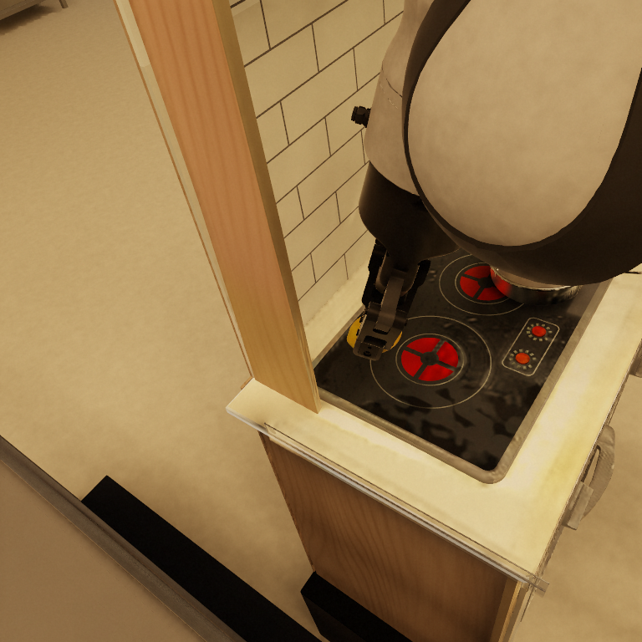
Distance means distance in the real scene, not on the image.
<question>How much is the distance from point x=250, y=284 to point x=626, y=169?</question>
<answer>The 3D distance between point x=250, y=284 and point x=626, y=169 comes to 31 centimetres.</answer>
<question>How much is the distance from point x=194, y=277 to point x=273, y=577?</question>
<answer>The 3D distance between point x=194, y=277 and point x=273, y=577 comes to 93 centimetres.</answer>
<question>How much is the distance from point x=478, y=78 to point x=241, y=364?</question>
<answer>The 3D distance between point x=478, y=78 and point x=241, y=364 comes to 134 centimetres.</answer>
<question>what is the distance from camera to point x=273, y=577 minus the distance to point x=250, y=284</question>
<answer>The camera's distance to point x=273, y=577 is greater than its distance to point x=250, y=284 by 66 centimetres.</answer>
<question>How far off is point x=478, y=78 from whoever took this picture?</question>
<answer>The camera's distance to point x=478, y=78 comes out to 15 centimetres.</answer>
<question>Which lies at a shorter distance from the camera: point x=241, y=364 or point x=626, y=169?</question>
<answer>Between point x=626, y=169 and point x=241, y=364, the nearer to the camera turns out to be point x=626, y=169.</answer>
